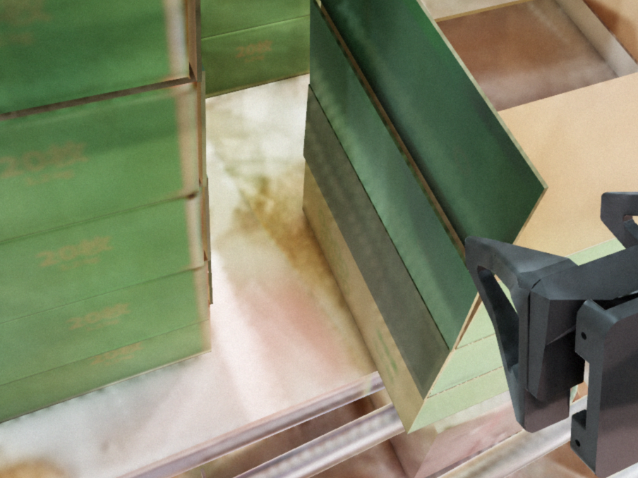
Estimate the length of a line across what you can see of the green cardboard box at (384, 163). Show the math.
Physical span ~ 25.2 cm
Edge pixels: (338, 39), (467, 381)
Apparent span = sqrt((467 - 338)**2 + (381 - 39)**2) = 366 px
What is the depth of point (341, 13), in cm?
47.1
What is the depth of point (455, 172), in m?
0.386
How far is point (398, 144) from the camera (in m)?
0.434
